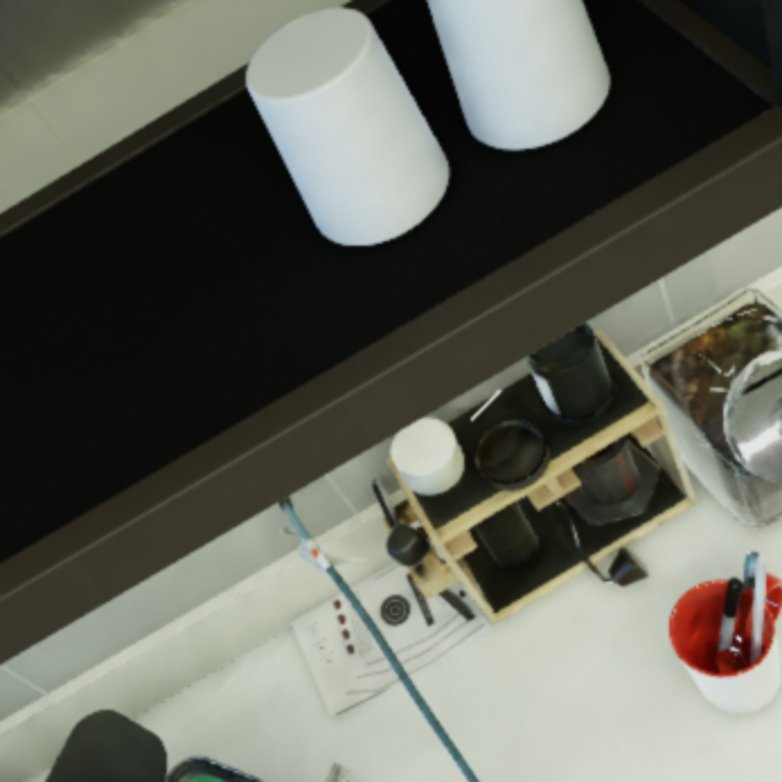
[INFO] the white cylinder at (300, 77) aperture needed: 79 mm
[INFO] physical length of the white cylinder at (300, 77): 134 mm
